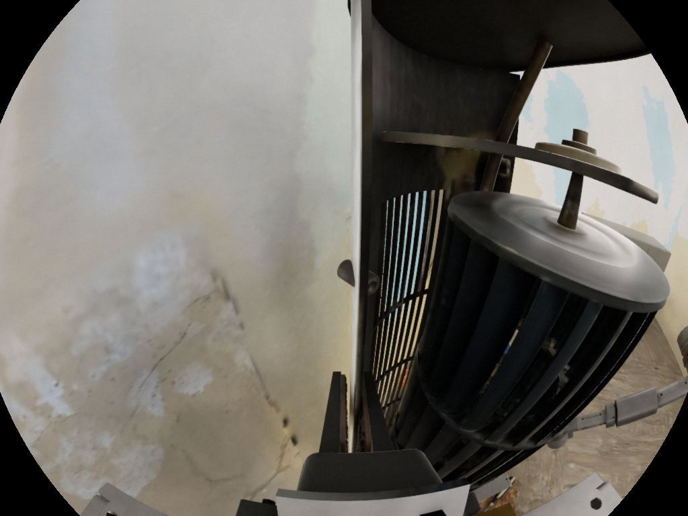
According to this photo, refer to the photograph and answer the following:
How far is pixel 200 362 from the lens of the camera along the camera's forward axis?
0.473 ft

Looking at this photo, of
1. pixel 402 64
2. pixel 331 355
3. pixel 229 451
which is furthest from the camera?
pixel 331 355

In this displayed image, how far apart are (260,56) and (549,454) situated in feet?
6.098

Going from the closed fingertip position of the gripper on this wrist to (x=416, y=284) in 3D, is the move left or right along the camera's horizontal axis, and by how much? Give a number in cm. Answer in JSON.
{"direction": "right", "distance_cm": 4.2}

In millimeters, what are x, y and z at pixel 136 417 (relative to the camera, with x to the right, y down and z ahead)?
(-129, 99, 98)

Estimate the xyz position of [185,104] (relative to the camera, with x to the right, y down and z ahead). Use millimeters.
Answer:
(-83, -81, 99)

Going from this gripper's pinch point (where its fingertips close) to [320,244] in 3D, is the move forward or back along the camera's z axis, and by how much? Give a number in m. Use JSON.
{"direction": "forward", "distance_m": 0.123}

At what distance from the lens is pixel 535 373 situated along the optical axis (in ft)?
0.386

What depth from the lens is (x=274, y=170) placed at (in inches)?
6.70

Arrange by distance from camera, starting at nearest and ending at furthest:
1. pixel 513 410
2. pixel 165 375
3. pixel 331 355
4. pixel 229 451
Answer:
pixel 513 410, pixel 165 375, pixel 229 451, pixel 331 355

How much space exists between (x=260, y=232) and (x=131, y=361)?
122mm

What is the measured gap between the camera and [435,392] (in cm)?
8.7

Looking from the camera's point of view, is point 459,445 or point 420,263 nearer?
point 420,263

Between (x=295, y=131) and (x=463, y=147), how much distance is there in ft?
0.491

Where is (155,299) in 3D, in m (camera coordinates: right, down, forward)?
(-0.103, 0.023, 0.111)

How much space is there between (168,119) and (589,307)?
17.3 cm

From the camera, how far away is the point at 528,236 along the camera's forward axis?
5.4cm

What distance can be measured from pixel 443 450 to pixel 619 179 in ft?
0.406

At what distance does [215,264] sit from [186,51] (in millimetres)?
129

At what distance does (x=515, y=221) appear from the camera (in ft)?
0.223

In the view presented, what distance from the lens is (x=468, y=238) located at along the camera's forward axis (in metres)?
0.067

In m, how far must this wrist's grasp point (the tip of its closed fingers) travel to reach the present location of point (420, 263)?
0.085

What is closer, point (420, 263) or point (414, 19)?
point (414, 19)

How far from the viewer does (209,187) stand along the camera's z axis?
0.422 feet

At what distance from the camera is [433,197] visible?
1.993 ft

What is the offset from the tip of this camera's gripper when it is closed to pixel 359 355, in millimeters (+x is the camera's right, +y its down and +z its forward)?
(1, -39, -45)
